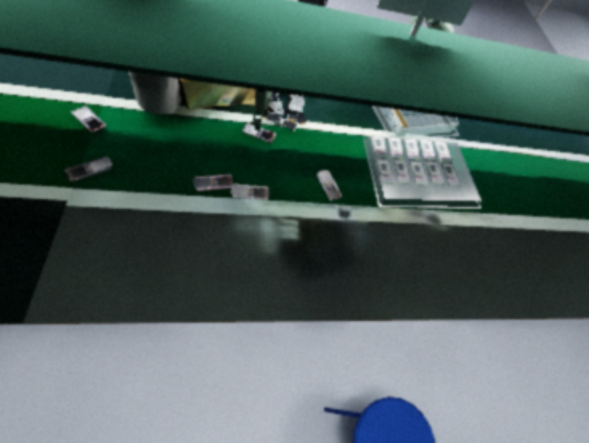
Tell me how far into the scene the clear plastic tray at column 384, row 199 sits, measured from the camera. Reply in plain English.
The distance between the lens and the clear plastic tray at column 384, row 199 is 1.41 m.
Who's farther from the camera here, the surface at column 475, row 390 or the surface at column 220, row 44? Reply in plain English.
For the surface at column 475, row 390 versus the surface at column 220, row 44, the deeper object is the surface at column 475, row 390.
Which of the surface at column 105, row 297 and the phone at column 77, row 170 is at the greater distance from the camera? Reply in plain English.
Ranking the surface at column 105, row 297 and the phone at column 77, row 170 by depth, the farther comes out as the phone at column 77, row 170.
Please report the distance between the lens and the green conveyor belt at column 143, row 138. Reply in plain English.
The green conveyor belt at column 143, row 138 is at a depth of 1.42 m.
Are the camera and the surface at column 174, row 398 separated by more than 3.2 m?
nope
I want the one farther from the camera, the surface at column 321, row 219 or the surface at column 18, row 0. Reply in plain English.
Between the surface at column 18, row 0 and the surface at column 321, row 219, the one that lies farther from the camera is the surface at column 321, row 219.
Work out how far the surface at column 190, row 175 is from the camera's viewpoint. Reply in plain English.
From where the picture was taken, the surface at column 190, row 175 is about 1.36 m away.
